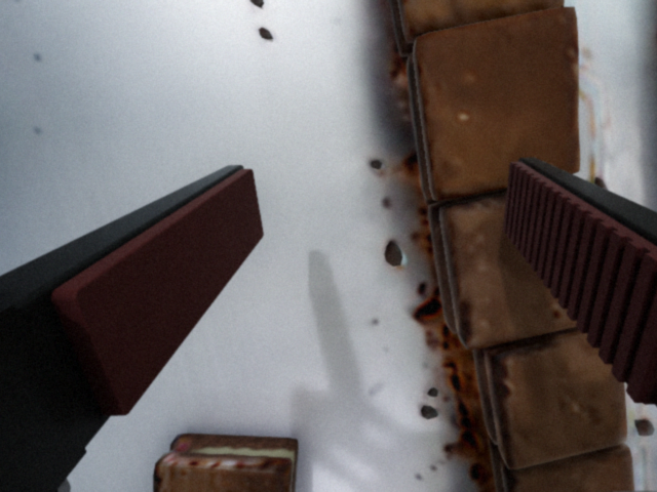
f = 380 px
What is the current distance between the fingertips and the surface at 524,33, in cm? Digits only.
7.5
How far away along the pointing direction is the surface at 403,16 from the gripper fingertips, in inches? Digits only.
1.5
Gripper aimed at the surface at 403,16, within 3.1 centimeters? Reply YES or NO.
NO
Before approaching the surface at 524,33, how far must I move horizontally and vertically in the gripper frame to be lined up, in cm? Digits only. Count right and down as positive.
4.9, -4.7
